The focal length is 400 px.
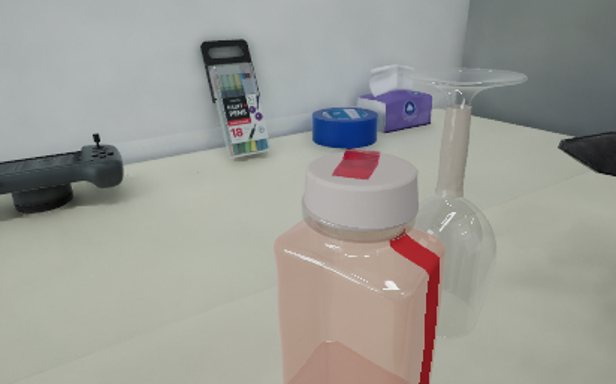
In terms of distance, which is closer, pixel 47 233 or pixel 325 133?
pixel 47 233

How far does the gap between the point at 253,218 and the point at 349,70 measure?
1.541ft

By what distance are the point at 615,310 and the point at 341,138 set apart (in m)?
0.435

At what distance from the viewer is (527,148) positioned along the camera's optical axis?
2.232 ft

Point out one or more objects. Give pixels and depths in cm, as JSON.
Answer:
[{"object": "blue tape roll", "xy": [325, 121], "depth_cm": 68.2}, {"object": "marker pen case", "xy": [247, 135], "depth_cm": 63.1}, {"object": "white bottle cap", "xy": [361, 189], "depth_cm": 12.4}, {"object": "dark gray game controller", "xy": [91, 169], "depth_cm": 45.5}, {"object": "clear wine glass", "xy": [461, 287], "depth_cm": 27.0}]

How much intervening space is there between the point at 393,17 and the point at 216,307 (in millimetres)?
721

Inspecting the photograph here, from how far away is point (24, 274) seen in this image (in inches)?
14.07

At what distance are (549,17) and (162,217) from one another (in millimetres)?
814

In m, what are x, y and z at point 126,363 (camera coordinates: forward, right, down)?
(0.269, -0.123, 0.114)

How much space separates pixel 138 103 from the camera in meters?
0.609

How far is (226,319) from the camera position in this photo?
1.014 feet

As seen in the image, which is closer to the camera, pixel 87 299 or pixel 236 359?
pixel 236 359

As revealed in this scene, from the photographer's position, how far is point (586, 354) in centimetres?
28.5

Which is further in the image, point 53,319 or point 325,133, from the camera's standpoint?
point 325,133

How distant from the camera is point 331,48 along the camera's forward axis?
2.508 ft

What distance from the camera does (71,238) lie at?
41.6 centimetres

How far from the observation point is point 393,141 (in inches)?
28.65

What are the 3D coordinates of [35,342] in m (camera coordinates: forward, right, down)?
(0.284, -0.197, 0.108)
